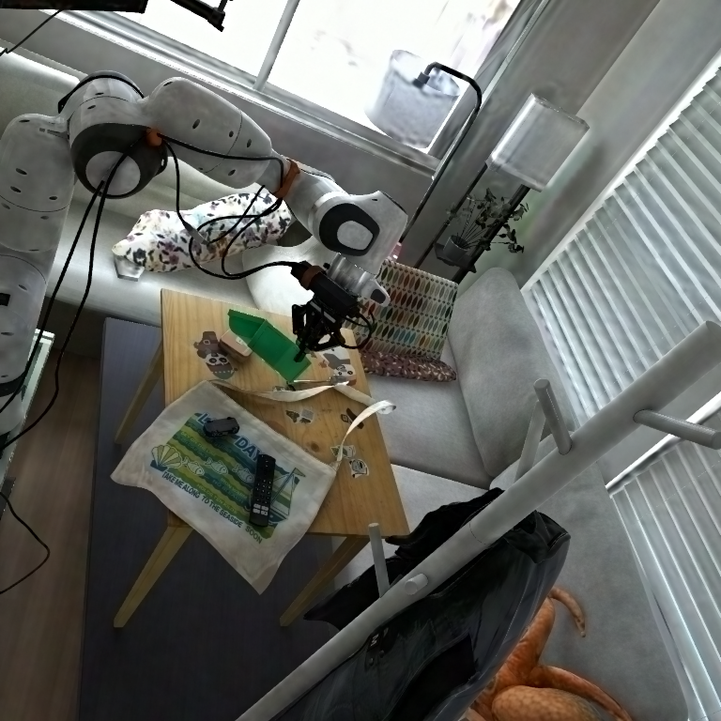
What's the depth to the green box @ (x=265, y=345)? 128.1 centimetres
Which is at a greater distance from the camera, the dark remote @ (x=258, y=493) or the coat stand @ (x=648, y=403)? the dark remote
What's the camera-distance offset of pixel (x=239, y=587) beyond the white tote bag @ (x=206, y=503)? 51.3 centimetres
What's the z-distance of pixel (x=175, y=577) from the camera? 164.8 centimetres
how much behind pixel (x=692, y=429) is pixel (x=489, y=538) 22.5 centimetres
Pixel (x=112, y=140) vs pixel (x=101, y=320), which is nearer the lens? pixel (x=112, y=140)
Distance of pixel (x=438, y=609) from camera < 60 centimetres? no
